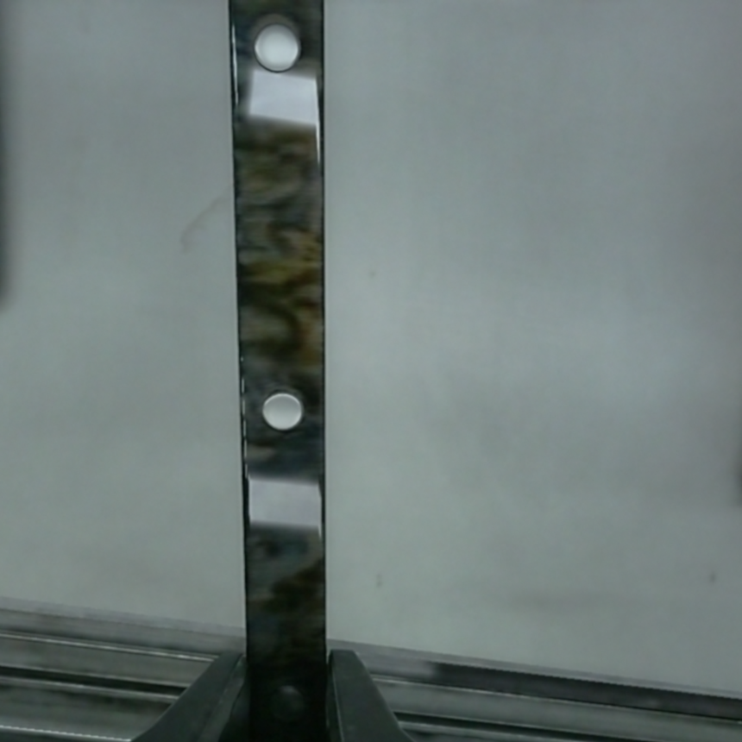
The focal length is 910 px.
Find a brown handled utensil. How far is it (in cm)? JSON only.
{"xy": [271, 516], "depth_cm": 13.1}
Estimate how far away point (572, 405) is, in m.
0.219
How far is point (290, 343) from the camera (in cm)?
12.4
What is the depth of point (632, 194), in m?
0.201
